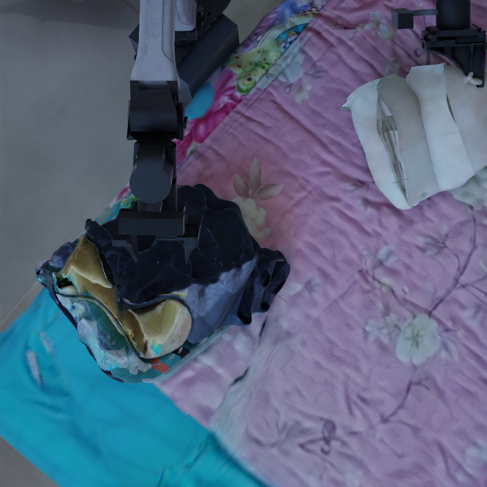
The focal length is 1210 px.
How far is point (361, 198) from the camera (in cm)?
214.3
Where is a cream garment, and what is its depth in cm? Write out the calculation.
Pixel: (402, 129)
Endpoints: (407, 75), (456, 187)
Apparent size = √((456 - 407)² + (187 - 75)²) = 122 px
True size ≈ 21.1 cm
Distance from the camera = focal length · true size / apparent size = 1210 · 21.1 / 122 = 209.3 cm
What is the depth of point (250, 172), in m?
2.15
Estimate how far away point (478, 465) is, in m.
2.10
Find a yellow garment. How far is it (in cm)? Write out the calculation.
Pixel: (149, 333)
Endpoints: (66, 260), (181, 345)
Apparent size = √((181 - 66)² + (345 - 260)²) = 143 px
True size ≈ 23.2 cm
Distance from the camera = focal length · true size / apparent size = 1210 · 23.2 / 143 = 196.3 cm
